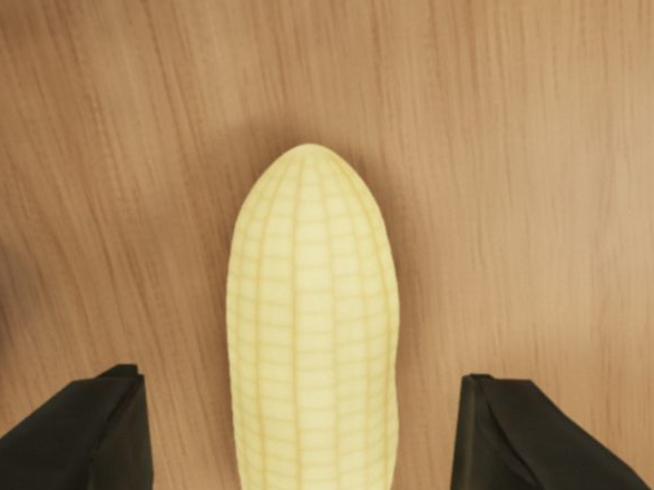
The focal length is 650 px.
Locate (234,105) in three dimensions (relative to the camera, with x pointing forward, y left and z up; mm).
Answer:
(129, 18, 28)

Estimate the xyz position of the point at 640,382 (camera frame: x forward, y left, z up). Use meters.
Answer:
(0.147, -0.070, -0.031)

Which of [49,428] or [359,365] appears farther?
[359,365]

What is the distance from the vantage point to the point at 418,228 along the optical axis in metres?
0.136

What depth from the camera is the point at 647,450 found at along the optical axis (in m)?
0.153

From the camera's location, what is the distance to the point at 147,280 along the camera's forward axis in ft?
0.458

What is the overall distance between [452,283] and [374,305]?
0.116 ft

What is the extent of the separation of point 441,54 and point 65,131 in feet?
0.250

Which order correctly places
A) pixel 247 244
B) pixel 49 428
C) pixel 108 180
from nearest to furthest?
pixel 49 428 < pixel 247 244 < pixel 108 180

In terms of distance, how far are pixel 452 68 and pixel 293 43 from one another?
0.031 m

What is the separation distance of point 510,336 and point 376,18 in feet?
0.240

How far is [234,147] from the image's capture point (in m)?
0.131

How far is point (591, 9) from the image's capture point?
124 mm

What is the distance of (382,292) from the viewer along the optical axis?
112 millimetres

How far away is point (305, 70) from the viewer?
12.7cm

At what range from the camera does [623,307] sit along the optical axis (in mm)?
142

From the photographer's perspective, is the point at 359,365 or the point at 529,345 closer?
the point at 359,365
